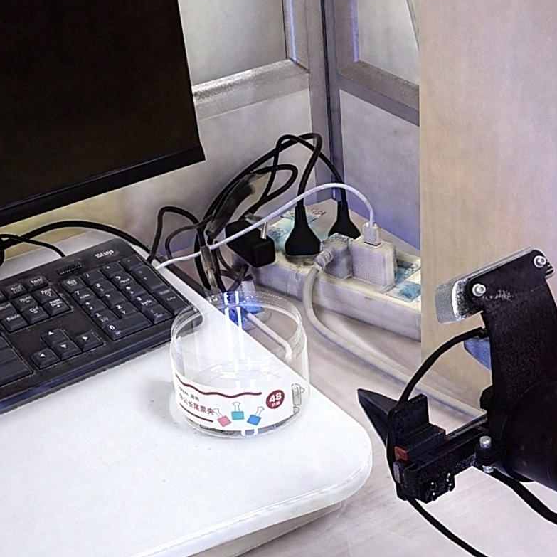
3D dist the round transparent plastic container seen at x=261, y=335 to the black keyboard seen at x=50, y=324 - 18 cm
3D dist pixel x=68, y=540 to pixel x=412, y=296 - 43 cm
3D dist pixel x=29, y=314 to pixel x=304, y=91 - 43 cm
